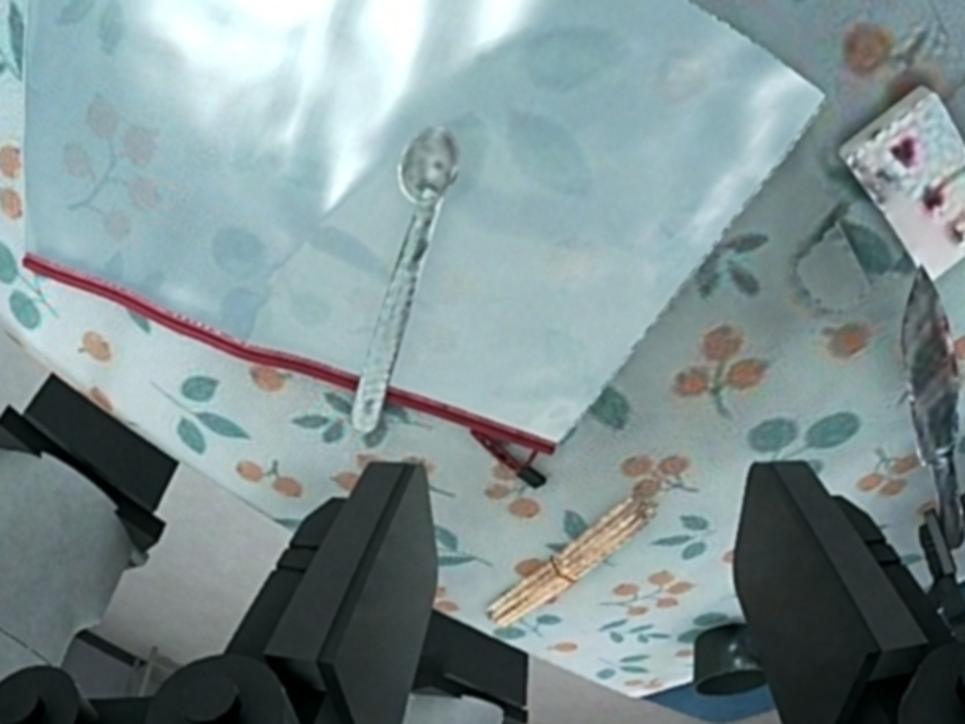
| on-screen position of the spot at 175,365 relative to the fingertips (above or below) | above |
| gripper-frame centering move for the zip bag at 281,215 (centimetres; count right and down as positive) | [-12.7, -2.6] |
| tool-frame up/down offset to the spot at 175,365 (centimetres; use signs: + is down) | +5.7 |
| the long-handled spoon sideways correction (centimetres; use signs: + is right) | -5.7 |
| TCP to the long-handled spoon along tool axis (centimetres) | 17.9 |
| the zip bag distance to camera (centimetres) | 23.9 |
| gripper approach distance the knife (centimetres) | 14.0 |
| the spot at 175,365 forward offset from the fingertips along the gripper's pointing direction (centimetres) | 22.3 |
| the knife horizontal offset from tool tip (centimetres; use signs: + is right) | +16.2 |
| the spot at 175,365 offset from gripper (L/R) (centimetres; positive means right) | -23.0 |
